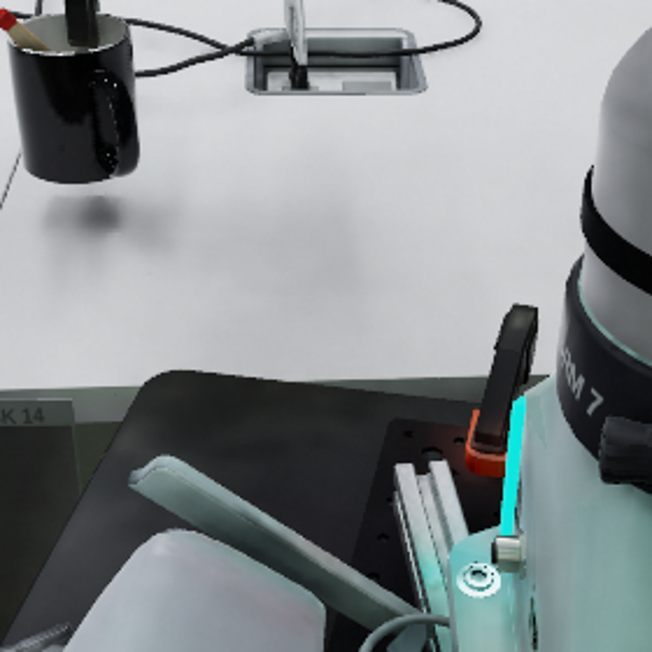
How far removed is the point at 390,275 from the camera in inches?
35.43

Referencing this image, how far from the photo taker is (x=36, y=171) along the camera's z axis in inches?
36.37

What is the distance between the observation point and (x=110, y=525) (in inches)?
25.19

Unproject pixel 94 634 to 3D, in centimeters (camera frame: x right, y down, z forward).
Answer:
(-7.4, 9.9, 44.4)

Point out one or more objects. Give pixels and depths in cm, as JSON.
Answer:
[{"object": "black mug", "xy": [87, 105], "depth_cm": 88.9}]

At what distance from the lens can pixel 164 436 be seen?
27.34 inches

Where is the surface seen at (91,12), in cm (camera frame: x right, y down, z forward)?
(-16.3, -21.9, 92.4)

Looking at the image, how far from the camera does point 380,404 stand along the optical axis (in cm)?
71.7

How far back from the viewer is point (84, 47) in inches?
37.26

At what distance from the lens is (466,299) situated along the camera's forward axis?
87.6cm

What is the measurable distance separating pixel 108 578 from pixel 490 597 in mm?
190

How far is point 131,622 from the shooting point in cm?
43.6
